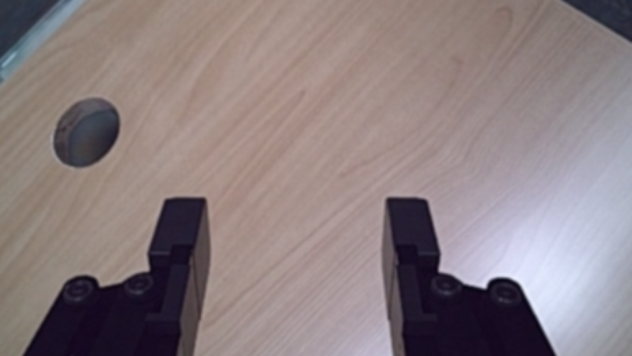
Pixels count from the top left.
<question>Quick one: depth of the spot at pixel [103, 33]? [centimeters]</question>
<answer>Close to 51.5 centimeters.</answer>
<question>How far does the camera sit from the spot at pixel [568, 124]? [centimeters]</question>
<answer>About 40.1 centimeters from the camera.</answer>
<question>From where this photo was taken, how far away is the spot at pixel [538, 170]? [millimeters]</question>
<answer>It's about 396 millimeters away.</answer>
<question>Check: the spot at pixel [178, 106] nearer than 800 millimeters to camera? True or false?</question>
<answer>true</answer>
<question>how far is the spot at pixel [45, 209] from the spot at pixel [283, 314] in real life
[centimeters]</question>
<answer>They're about 17.7 centimeters apart.</answer>
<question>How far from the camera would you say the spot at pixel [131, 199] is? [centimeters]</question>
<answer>It's 46.1 centimeters away.</answer>
